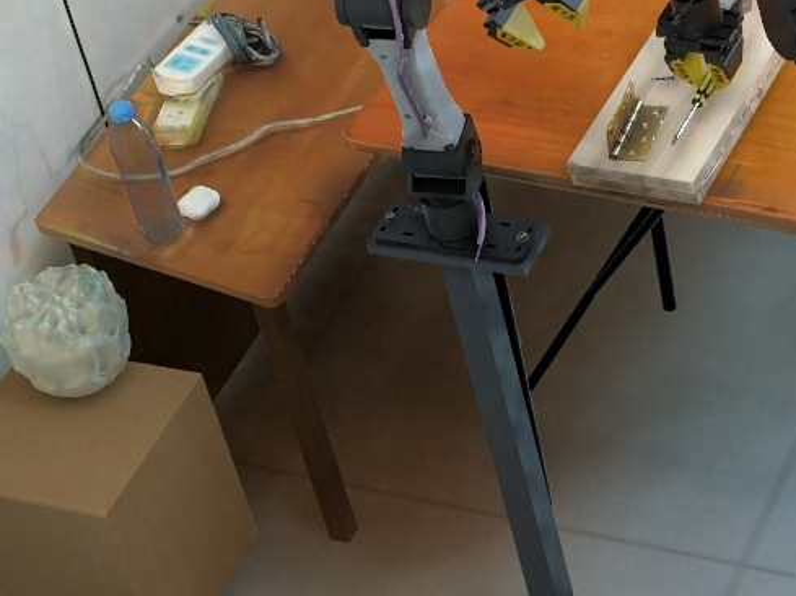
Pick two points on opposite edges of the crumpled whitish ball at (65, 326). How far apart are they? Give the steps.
Physical span ≈ 17.9 cm
Endpoints: (65, 265), (65, 396)
Span in pixels = 396 - 265 = 131 px
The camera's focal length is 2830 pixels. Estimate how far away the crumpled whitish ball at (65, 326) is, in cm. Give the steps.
Distance = focal length × physical span / span in pixels = 2830 × 17.9 / 131 = 386.7 cm
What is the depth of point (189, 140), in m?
3.954
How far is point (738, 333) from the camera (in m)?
4.275
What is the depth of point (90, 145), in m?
4.068
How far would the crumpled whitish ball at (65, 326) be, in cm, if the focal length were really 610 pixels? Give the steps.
Distance = focal length × physical span / span in pixels = 610 × 17.9 / 131 = 83.4 cm
